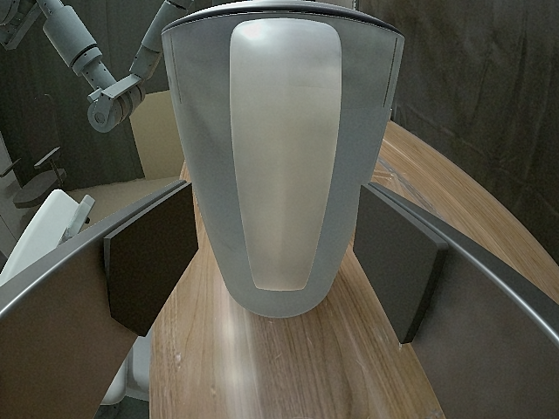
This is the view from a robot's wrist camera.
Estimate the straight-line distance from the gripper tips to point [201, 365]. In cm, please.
20.1 cm

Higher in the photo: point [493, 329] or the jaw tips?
the jaw tips

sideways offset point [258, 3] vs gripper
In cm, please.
0.7 cm left

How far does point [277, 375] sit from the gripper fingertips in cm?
18.7 cm

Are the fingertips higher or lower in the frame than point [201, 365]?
higher

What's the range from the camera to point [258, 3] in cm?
7.3 cm

